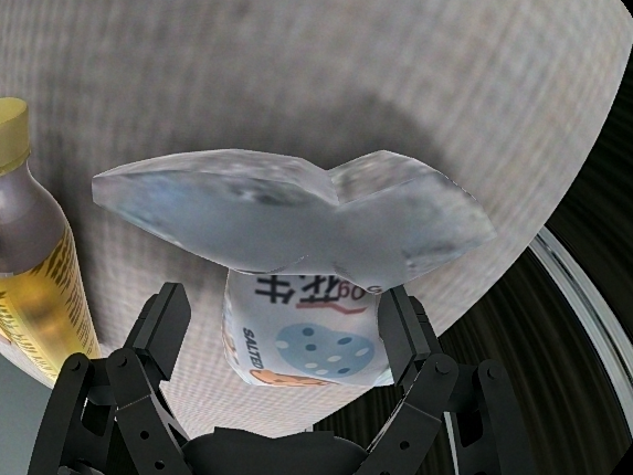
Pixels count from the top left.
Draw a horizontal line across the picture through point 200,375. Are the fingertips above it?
Yes

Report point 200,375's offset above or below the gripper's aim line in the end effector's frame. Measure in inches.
Down by 4.5 inches

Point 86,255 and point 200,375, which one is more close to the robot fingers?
Point 86,255

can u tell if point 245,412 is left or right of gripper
Left

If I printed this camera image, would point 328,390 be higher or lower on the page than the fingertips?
Lower

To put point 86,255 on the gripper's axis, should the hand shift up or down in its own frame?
Up

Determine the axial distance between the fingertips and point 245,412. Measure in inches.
Roughly 1.0 inches

